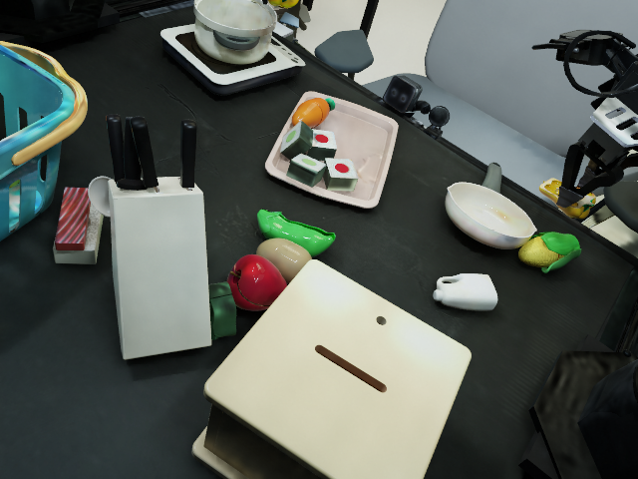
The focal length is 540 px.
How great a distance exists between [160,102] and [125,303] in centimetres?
38.2

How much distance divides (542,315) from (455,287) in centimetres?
12.2

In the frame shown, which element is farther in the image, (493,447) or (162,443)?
(493,447)

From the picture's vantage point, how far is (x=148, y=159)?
41.1 cm

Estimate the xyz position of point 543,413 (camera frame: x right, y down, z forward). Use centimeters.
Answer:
(20.5, 15.9, 49.1)

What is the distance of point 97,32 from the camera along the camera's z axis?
31.79 inches

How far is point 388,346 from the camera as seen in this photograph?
1.330 feet

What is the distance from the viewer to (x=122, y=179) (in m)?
0.430

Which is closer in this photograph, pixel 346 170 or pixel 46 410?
pixel 46 410

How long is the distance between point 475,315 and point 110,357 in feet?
1.238

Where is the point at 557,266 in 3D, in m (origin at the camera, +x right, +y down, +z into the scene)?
(0.291, 0.033, 0.656)

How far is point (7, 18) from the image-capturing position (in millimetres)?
715

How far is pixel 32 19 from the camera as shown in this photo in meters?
0.727

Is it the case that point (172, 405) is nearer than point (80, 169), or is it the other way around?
point (172, 405)

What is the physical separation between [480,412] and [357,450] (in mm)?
216

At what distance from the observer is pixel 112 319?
1.611 ft

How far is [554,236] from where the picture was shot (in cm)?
65.7
